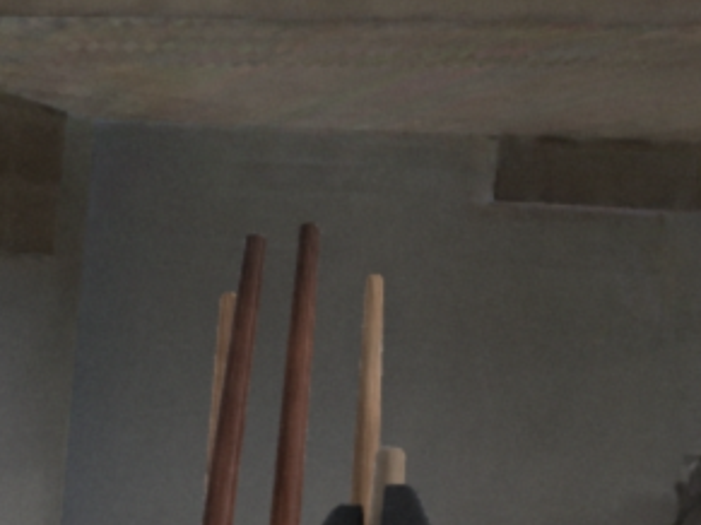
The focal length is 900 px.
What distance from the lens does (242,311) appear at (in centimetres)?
18.7

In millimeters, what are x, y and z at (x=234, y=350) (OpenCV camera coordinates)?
(-23, 18, 184)

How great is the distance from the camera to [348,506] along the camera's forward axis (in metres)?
0.097

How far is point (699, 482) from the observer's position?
31.2 cm

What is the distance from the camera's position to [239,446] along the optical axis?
0.177 m

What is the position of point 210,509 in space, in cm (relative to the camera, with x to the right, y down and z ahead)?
(-2.6, 4.6, 17.1)

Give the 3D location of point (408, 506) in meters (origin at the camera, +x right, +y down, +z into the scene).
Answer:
(0.006, 0.024, 0.090)

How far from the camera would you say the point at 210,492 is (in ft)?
0.566

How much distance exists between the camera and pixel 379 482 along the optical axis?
0.103 meters

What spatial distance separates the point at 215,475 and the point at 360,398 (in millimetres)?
32

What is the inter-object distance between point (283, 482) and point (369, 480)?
17mm

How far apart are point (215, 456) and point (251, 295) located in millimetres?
34

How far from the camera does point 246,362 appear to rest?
18.3 cm

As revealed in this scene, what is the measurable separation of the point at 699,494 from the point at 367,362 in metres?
0.185

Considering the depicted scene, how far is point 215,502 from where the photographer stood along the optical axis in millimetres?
171

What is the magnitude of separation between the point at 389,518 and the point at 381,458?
0.016 m

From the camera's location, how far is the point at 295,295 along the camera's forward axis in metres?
0.192
